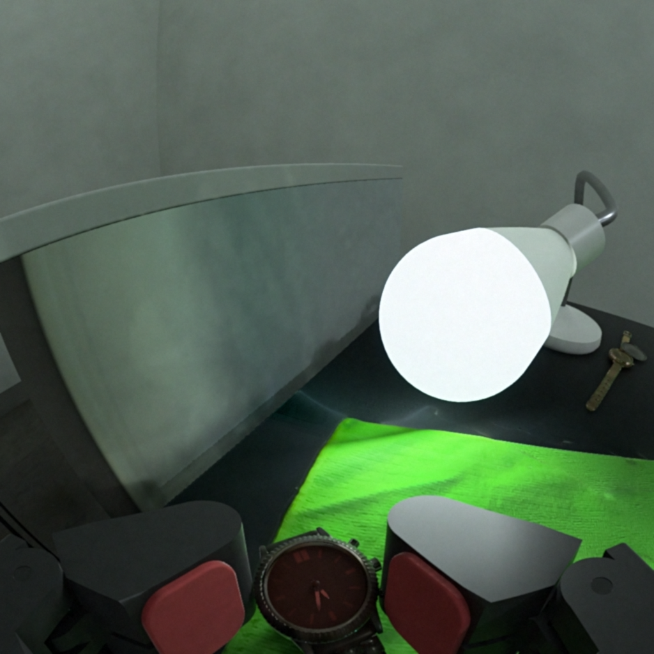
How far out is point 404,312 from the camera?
0.461 ft

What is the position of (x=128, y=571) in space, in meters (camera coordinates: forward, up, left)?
(0.053, -0.057, 0.046)

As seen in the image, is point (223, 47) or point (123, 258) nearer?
point (123, 258)

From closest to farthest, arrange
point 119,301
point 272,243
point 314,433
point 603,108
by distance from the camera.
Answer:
point 119,301, point 314,433, point 272,243, point 603,108

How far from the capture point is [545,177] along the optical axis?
674 mm

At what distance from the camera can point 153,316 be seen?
0.183 meters

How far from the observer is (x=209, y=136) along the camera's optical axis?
121.8 centimetres

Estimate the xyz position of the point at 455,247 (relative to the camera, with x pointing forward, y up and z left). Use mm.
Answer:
(135, 35, -56)

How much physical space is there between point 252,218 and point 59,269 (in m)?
0.142

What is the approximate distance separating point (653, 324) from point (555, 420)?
34.03 inches

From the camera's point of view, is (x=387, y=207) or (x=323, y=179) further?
(x=387, y=207)

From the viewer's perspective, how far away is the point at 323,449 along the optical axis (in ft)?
0.636

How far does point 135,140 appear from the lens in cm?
129.9

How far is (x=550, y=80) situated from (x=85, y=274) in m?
1.002

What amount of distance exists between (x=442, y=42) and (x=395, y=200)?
0.667m

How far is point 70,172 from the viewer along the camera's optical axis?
1077mm

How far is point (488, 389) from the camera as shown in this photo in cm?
13.6

